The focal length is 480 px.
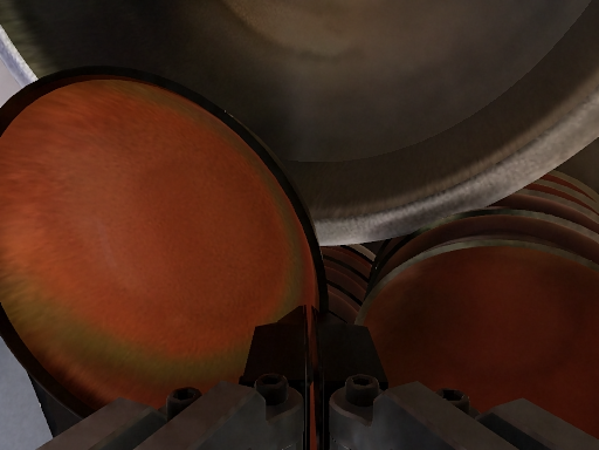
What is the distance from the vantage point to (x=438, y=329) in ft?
0.808

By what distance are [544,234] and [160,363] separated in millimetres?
177

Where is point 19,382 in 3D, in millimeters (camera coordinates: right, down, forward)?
(-240, 135, 412)

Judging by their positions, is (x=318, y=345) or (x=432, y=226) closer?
(x=318, y=345)

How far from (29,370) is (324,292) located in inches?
4.52

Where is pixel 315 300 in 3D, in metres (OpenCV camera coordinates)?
(0.004, 0.021, 0.137)

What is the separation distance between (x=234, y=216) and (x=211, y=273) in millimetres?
26

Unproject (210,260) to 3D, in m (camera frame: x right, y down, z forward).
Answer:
(-0.033, 0.013, 0.178)

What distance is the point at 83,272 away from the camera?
0.604 feet

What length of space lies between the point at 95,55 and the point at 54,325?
0.610 ft

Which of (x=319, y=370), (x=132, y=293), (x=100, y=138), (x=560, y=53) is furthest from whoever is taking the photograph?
(x=560, y=53)

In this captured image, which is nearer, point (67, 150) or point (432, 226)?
point (67, 150)

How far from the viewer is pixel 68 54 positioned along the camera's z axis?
0.928ft

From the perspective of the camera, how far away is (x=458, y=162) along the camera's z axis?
0.728ft

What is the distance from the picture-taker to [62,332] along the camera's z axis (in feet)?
0.584

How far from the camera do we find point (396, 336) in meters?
0.238

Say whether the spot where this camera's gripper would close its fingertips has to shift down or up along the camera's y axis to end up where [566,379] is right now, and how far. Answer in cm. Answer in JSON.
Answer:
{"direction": "down", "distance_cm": 4.5}

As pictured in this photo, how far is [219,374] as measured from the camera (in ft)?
0.571

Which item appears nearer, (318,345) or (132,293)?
(318,345)

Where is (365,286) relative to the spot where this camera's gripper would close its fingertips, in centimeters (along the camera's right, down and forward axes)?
(4.2, 1.4, 17.8)

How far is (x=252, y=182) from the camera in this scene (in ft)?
0.521

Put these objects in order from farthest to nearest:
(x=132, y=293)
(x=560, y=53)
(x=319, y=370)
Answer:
(x=560, y=53) → (x=132, y=293) → (x=319, y=370)

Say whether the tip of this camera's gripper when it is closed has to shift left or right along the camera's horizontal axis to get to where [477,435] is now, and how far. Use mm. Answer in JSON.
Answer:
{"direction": "right", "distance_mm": 17}

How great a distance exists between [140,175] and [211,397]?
128mm

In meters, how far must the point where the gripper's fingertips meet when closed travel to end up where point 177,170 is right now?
0.069

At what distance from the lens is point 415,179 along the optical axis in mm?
232

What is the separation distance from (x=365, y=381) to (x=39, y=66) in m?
0.273
